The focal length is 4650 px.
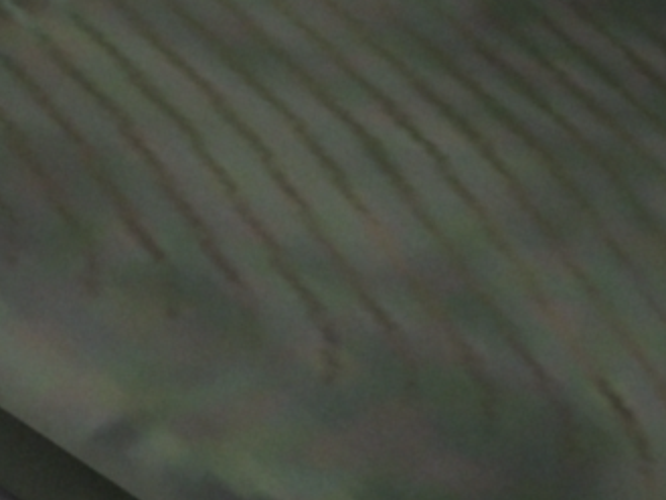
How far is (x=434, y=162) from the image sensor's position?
0.54 metres

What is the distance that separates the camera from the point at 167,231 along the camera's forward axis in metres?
0.52

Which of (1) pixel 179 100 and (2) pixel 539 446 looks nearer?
(2) pixel 539 446

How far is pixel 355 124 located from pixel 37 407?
6.1cm

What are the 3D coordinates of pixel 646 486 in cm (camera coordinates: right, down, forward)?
(3.4, 2.6, 50.5)

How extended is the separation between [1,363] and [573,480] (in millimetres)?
63

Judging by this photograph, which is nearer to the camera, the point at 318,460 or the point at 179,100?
the point at 318,460

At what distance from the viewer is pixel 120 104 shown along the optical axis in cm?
53.9

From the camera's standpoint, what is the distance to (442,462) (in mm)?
503

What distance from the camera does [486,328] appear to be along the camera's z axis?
1.703 feet

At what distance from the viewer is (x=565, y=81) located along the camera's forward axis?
555mm

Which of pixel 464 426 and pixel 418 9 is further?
pixel 418 9

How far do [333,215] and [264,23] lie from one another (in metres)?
0.04

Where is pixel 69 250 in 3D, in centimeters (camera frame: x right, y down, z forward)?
(-2.9, 0.0, 52.0)

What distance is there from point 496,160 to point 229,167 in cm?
3.2

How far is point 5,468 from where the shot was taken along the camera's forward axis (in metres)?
0.51

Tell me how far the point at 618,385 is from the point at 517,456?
0.057ft

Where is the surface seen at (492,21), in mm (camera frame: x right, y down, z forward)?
(19, -28, 562)

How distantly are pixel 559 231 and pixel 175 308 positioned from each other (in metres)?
0.05

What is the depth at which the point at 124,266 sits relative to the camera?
51.9 cm

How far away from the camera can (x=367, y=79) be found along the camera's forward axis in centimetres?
54.9
